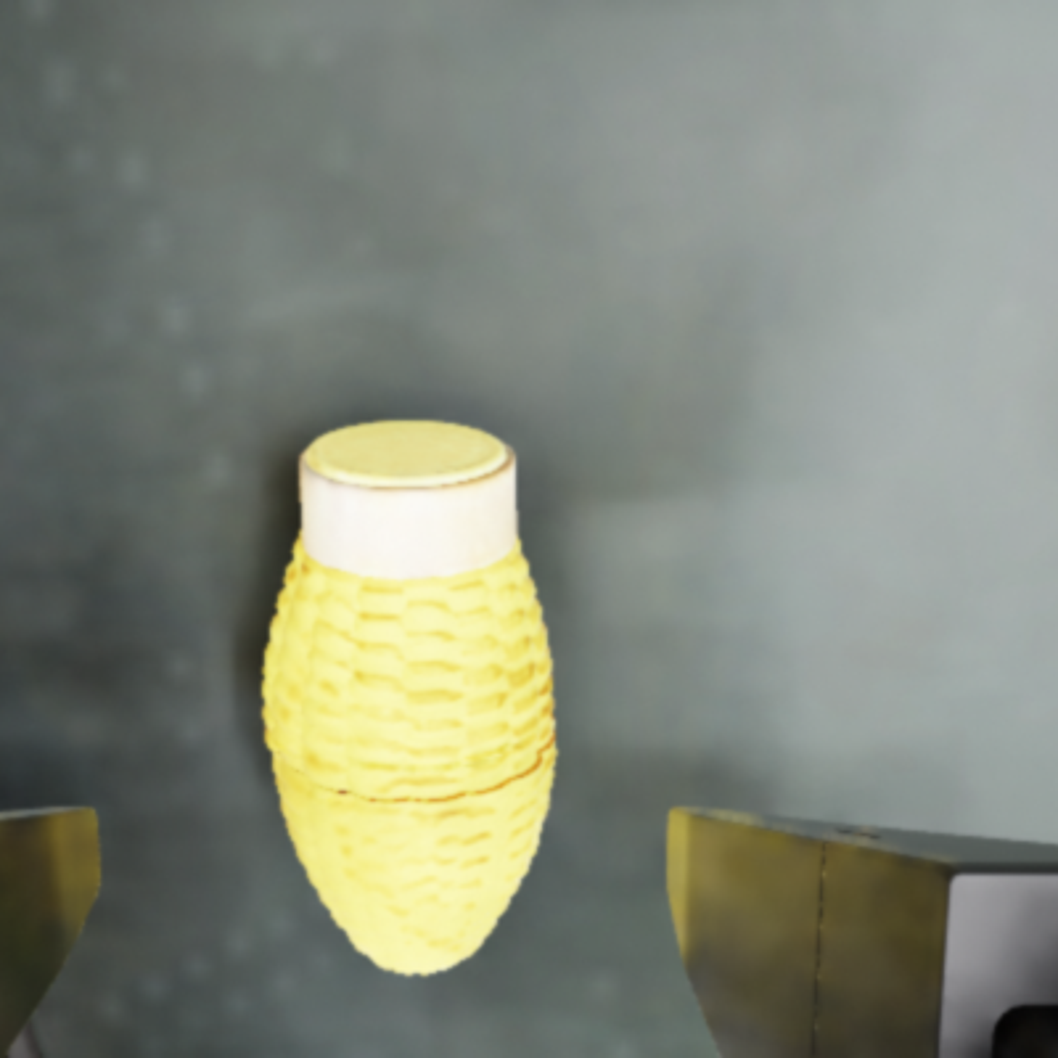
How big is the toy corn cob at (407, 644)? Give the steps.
Actual span: about 4.8 cm
Edge pixels: (407, 421), (407, 798)
Apparent span = 798 - 421 = 377 px
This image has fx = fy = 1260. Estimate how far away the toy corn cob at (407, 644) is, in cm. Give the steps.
Distance = focal length * actual span / apparent span = 1260 * 4.8 / 377 = 16.0 cm
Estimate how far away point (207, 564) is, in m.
0.19
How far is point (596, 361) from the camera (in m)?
0.17
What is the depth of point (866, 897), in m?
0.09
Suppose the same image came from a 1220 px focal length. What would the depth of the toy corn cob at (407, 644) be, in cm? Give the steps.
Distance = focal length * actual span / apparent span = 1220 * 4.8 / 377 = 15.5 cm
